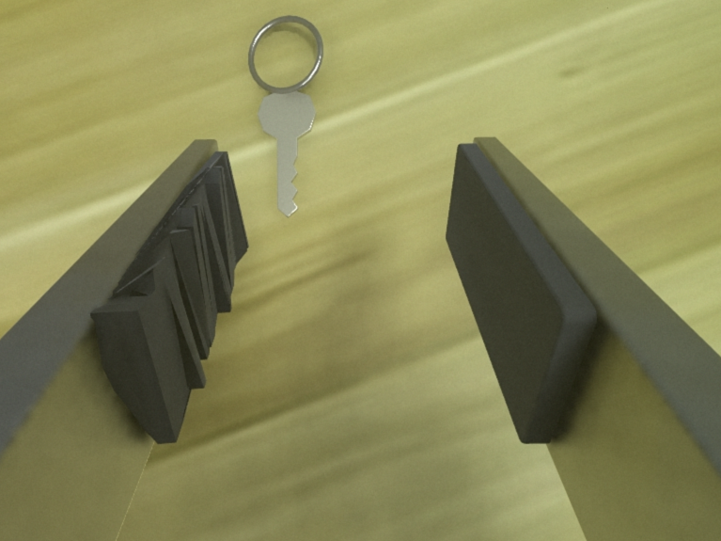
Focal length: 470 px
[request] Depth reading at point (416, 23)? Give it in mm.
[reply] 167 millimetres
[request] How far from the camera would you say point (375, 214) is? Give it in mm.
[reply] 156 millimetres
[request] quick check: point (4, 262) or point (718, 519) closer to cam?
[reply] Point (718, 519)
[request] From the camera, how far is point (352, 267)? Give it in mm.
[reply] 153 millimetres
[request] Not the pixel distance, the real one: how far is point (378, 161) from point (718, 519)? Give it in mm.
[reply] 141 millimetres
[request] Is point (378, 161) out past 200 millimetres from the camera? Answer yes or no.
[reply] No
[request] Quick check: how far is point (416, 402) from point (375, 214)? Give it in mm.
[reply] 62 millimetres
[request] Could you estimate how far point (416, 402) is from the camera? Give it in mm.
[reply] 147 millimetres
